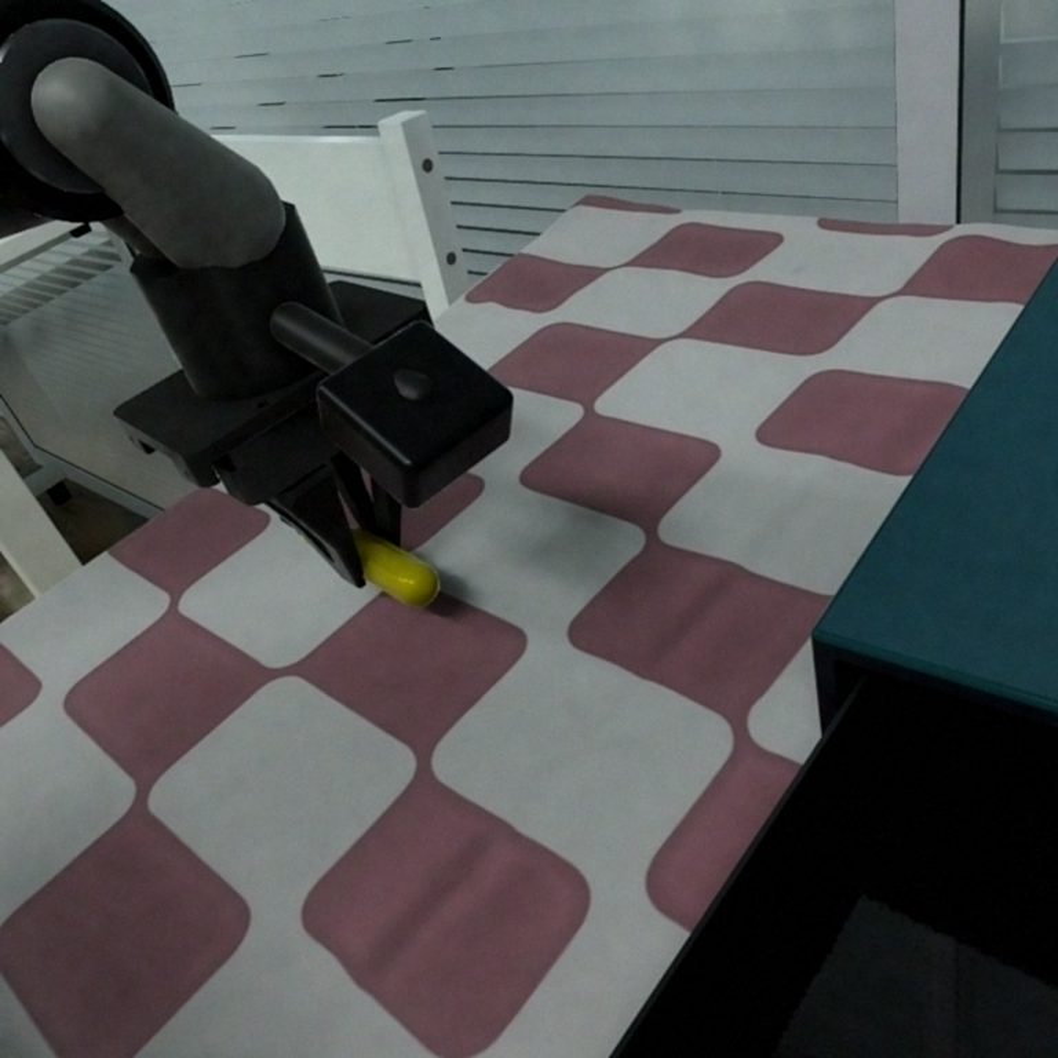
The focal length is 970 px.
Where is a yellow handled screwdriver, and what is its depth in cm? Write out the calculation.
Location: (401, 576)
Edges: (377, 586), (400, 548)
Apparent size = sqrt((400 - 377)^2 + (586 - 548)^2) = 44 px
True size: about 1.8 cm
Distance from the camera = focal length * true size / apparent size = 970 * 1.8 / 44 = 39.7 cm
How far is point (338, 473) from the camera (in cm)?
39.1
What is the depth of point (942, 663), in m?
0.23
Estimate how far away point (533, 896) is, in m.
0.29
